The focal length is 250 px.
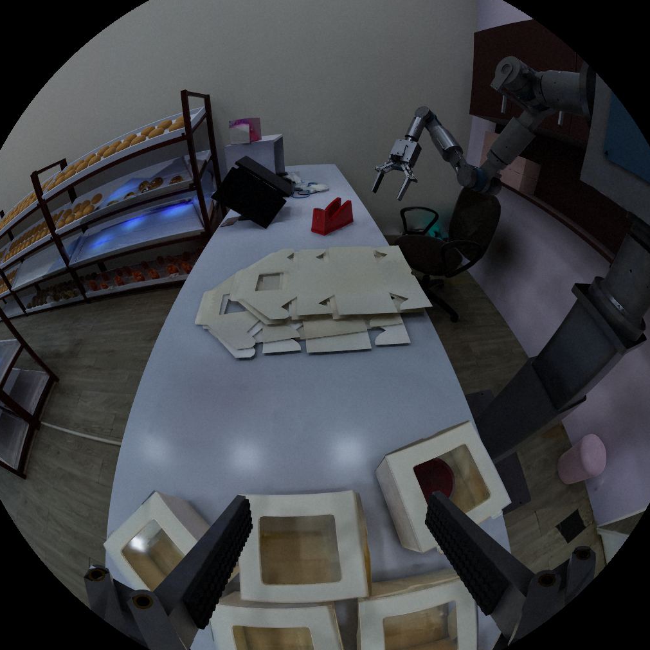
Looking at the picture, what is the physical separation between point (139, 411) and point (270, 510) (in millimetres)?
341

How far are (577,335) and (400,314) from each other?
0.376 metres

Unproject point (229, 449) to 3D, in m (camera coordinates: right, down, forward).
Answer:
(-0.151, 0.195, 0.349)

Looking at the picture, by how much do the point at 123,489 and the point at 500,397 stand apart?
2.630 ft

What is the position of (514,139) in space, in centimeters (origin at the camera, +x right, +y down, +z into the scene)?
(46.6, -45.5, 38.2)

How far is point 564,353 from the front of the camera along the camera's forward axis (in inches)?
12.37

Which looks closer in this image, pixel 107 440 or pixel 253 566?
pixel 253 566

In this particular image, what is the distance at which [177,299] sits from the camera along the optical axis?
612 millimetres

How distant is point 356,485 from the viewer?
312 millimetres

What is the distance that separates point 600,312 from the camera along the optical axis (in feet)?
0.741

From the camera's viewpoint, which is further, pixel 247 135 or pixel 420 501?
pixel 247 135

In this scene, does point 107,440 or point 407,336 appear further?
point 107,440

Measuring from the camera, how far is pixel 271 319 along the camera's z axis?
0.506 meters

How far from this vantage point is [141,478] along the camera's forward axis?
29.2 cm

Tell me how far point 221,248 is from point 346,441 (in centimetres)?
73.8

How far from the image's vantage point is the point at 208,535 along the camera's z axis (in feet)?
0.225

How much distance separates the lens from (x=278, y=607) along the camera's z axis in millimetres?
142
